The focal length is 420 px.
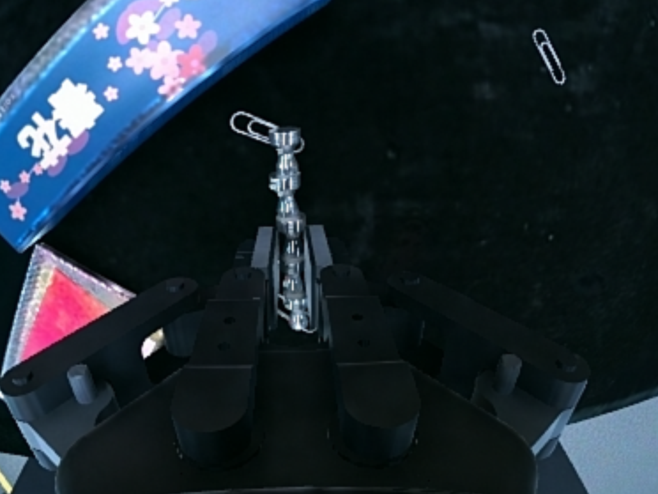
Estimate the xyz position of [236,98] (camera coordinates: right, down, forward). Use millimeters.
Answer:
(-37, -61, 161)

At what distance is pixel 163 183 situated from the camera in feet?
0.564

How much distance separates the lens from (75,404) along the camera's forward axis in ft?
0.240

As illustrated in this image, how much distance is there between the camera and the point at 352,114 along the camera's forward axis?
0.169 metres

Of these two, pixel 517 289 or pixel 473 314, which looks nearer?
pixel 473 314

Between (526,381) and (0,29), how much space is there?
9.22 inches

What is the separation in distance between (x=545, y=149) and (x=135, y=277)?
0.678ft

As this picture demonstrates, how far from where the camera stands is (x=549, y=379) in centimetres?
7.6

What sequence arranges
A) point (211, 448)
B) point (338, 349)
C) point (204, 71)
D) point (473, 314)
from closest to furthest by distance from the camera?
point (211, 448) → point (338, 349) → point (473, 314) → point (204, 71)

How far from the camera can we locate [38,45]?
13.9cm

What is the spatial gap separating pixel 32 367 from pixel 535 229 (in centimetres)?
21.3

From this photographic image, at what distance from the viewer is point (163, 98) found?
12.7 cm

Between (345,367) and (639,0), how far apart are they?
23.4cm

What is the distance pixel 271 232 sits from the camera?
0.481 feet

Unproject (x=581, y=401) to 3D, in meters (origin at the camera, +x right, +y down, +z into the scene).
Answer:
(0.187, 0.108, 0.258)

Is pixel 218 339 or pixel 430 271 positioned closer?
pixel 218 339

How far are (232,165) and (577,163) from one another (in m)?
0.167

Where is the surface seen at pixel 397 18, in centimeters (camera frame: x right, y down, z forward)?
(3.0, -9.3, 15.4)

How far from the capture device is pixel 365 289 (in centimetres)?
10.8

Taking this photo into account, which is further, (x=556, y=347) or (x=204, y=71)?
(x=204, y=71)

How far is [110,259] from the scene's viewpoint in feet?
0.601

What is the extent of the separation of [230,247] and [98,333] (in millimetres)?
104

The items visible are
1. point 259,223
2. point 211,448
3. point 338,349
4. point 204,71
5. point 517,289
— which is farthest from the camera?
point 517,289
